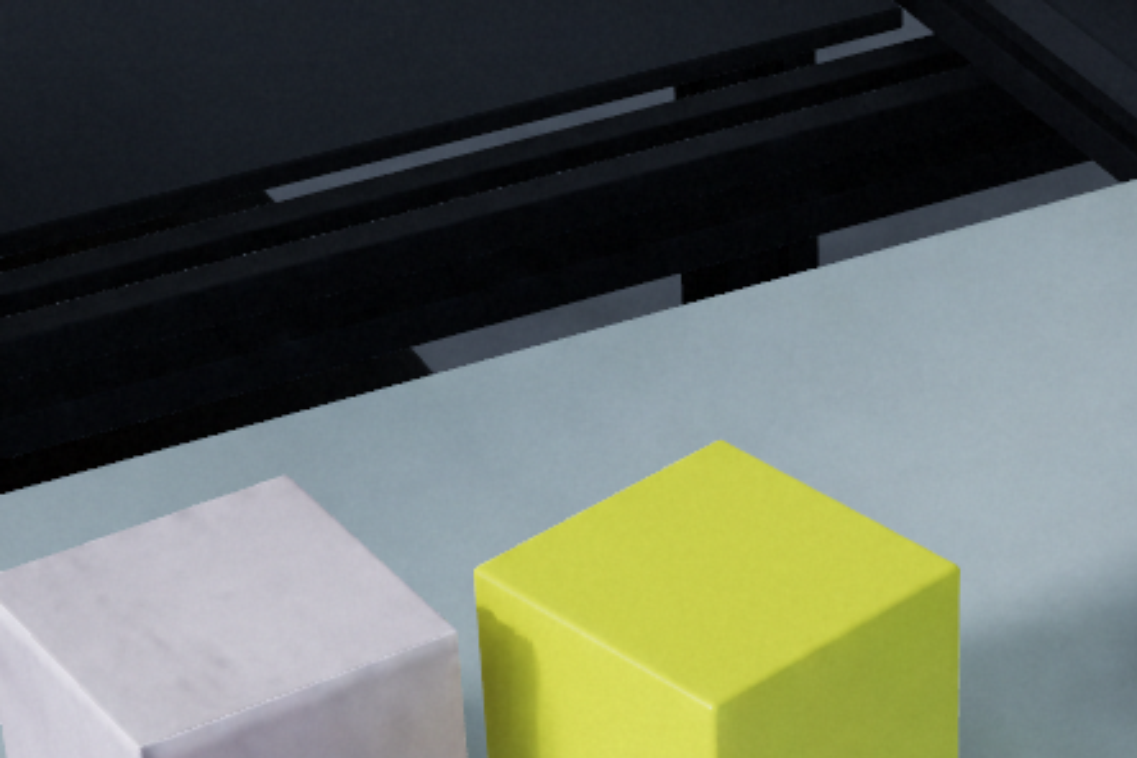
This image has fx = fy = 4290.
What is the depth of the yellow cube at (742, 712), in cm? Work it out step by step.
Real size ≈ 8.2 cm
Edges: (486, 731), (957, 697)
Apparent size = √((957 - 486)² + (731 - 697)²) = 472 px
Distance = focal length × real size / apparent size = 4290 × 8.2 / 472 = 74.5 cm
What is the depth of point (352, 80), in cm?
104.7
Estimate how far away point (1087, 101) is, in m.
1.033
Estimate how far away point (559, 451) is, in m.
0.875
